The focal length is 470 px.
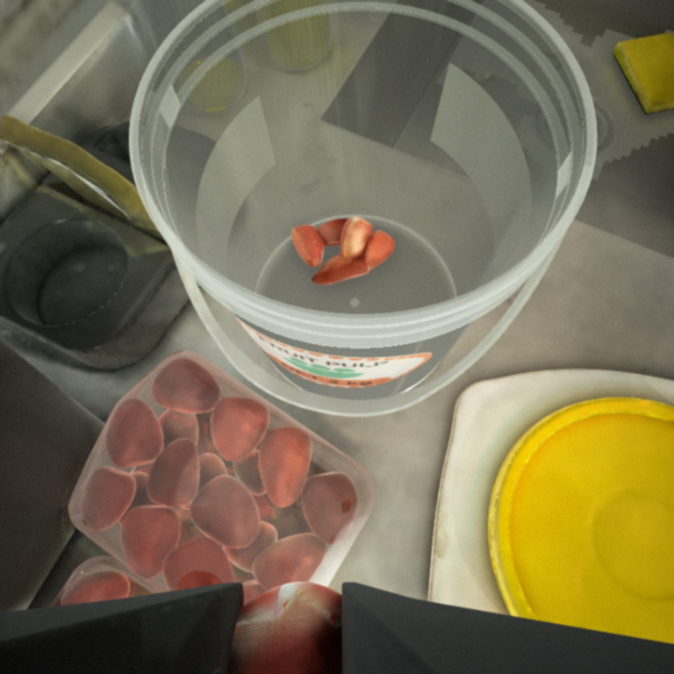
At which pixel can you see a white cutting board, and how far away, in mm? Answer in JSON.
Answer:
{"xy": [511, 412], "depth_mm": 295}

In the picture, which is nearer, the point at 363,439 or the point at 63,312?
the point at 363,439

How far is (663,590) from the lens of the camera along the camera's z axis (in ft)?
0.829

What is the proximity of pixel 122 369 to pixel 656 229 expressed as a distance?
0.600 metres

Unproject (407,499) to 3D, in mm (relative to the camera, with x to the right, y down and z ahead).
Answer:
(43, 99, 288)

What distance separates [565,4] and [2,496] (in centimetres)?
87.5

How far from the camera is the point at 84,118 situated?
343mm

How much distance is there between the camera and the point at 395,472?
0.294 metres

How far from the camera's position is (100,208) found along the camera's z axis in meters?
0.358

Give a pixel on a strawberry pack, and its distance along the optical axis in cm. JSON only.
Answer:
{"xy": [266, 512], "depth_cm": 23.9}

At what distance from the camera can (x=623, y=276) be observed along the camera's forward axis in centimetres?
33.2

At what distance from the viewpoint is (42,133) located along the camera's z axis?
0.900 ft

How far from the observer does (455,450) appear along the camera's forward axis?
28.9cm

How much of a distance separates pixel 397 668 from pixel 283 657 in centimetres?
5.1

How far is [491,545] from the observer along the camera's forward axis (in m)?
0.267

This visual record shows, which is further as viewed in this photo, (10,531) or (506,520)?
(506,520)

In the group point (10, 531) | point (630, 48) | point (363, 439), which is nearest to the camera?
point (10, 531)

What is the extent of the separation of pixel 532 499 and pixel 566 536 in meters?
0.025

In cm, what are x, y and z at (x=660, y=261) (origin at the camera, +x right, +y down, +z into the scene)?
(22.9, -5.3, 33.5)
